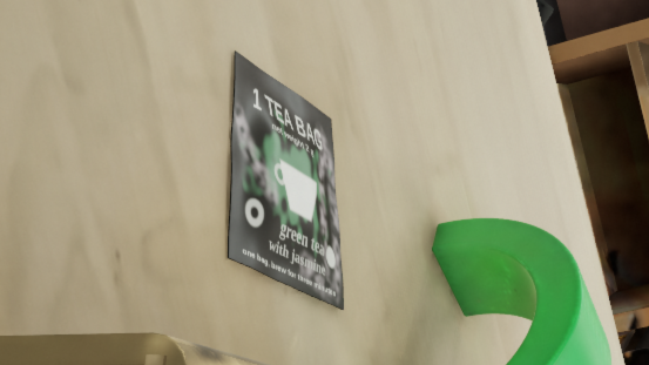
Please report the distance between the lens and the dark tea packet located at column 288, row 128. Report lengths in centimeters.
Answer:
44 centimeters
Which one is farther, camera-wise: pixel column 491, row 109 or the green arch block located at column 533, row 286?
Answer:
Pixel column 491, row 109
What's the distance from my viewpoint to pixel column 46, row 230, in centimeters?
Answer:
31 centimeters
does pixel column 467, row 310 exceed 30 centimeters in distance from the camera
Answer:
Yes
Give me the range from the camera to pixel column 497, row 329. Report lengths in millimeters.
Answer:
596 millimeters
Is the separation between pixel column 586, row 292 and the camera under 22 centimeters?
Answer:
No
